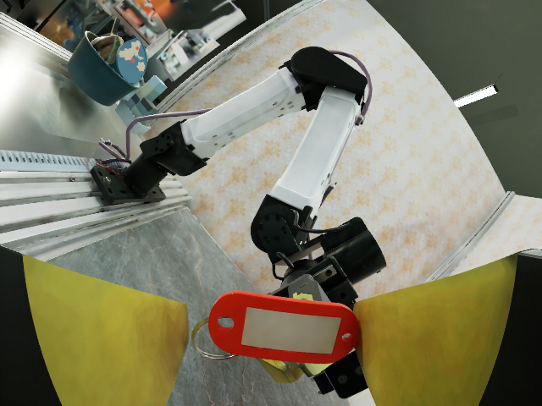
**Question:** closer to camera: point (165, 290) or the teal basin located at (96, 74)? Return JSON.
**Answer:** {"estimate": "point (165, 290)"}

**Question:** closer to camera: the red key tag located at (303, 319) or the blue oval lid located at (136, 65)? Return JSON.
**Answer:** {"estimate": "red key tag"}

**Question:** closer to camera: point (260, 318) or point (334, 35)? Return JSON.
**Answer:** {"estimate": "point (260, 318)"}

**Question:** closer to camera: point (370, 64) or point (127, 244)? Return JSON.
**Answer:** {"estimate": "point (127, 244)"}

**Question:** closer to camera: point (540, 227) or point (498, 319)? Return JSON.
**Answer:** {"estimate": "point (498, 319)"}

